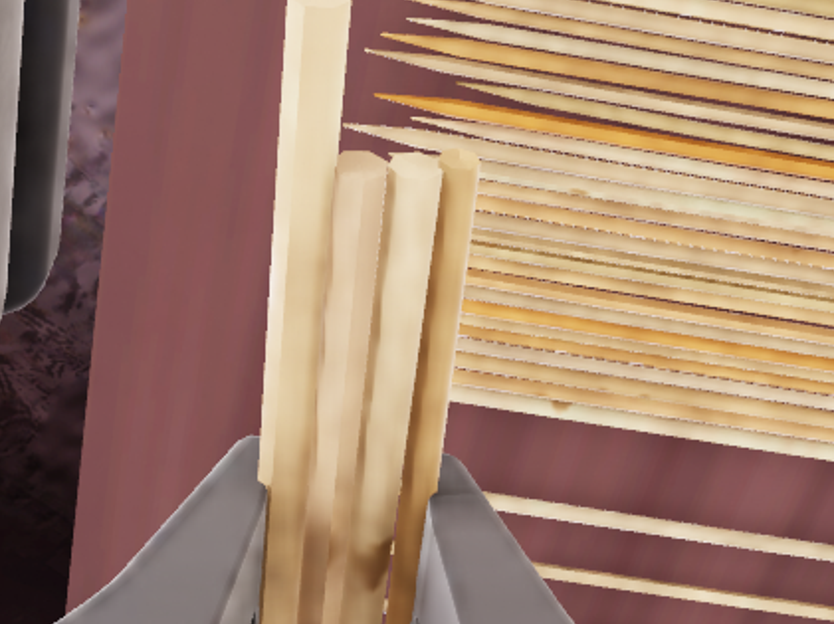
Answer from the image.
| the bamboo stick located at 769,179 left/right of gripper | right |
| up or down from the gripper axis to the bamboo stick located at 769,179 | down |
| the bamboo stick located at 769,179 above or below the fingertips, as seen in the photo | above |
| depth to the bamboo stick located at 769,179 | 10.8in |
